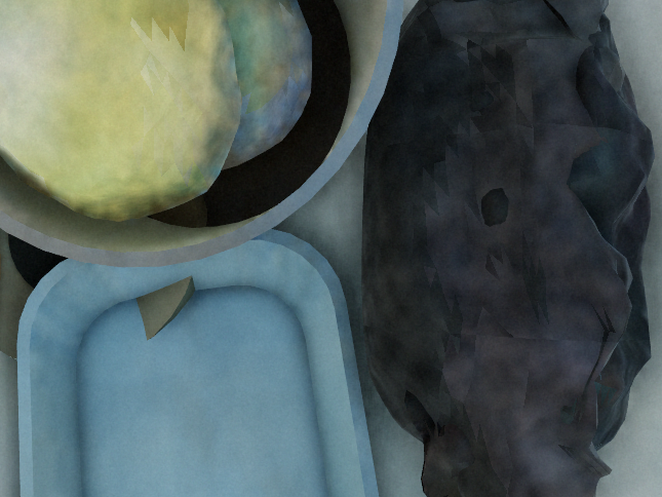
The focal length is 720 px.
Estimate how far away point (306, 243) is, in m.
0.176
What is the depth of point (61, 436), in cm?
17.5
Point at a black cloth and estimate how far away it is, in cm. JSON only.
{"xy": [510, 191], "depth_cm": 12.3}
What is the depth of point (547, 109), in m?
0.119
